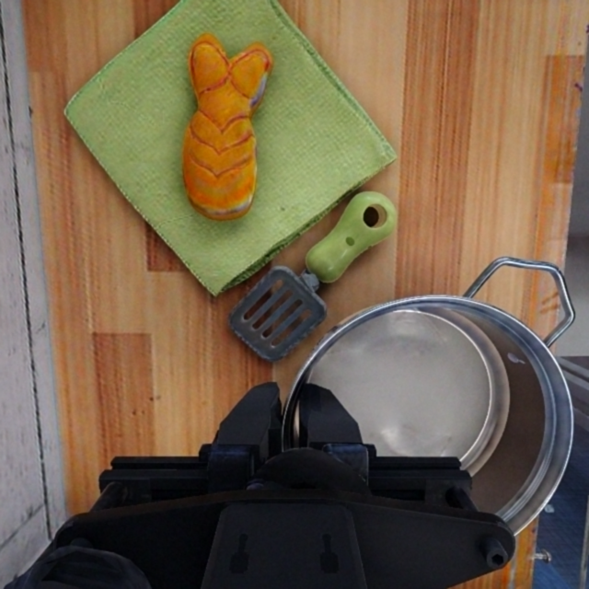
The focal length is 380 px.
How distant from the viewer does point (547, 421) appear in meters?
0.137

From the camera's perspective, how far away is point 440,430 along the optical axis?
0.536 ft

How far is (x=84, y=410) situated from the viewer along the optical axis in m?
0.195

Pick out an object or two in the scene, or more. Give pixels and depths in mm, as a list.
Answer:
- green handled utensil [344,240]: 165 mm

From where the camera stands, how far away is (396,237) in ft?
0.590

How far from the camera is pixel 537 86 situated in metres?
0.169

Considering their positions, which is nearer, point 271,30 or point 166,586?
point 166,586

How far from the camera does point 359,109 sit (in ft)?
0.544

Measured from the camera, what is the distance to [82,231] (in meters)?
0.181

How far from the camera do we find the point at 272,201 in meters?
0.171

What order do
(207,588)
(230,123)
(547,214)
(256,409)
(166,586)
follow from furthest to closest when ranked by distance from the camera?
1. (547,214)
2. (230,123)
3. (256,409)
4. (166,586)
5. (207,588)

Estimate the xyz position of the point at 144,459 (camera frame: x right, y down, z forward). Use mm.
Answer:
(-44, 49, 111)

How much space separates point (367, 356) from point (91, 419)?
0.146 meters

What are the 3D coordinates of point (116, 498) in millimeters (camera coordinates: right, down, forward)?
(-46, 53, 98)

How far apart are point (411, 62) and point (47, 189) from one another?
0.178 m

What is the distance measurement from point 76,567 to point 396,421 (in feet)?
0.416

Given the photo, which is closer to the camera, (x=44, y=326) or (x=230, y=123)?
(x=230, y=123)

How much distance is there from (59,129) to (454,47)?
0.599ft
